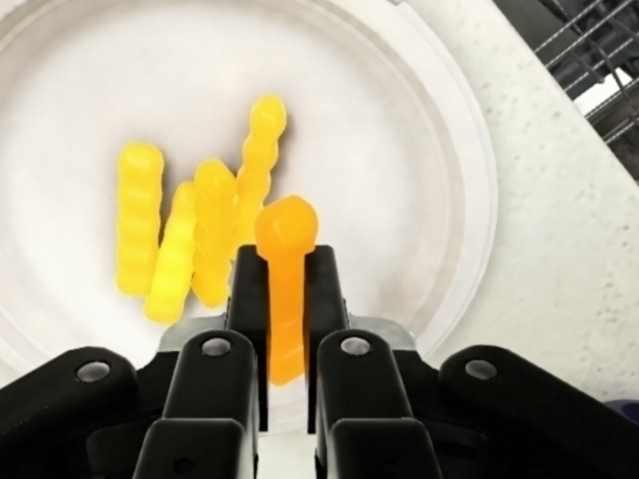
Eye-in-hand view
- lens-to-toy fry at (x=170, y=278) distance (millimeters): 219
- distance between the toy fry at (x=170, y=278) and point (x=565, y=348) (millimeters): 144
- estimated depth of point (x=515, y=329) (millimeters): 246
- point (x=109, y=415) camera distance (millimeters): 96
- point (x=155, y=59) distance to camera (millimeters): 191
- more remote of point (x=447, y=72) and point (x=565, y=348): point (x=565, y=348)
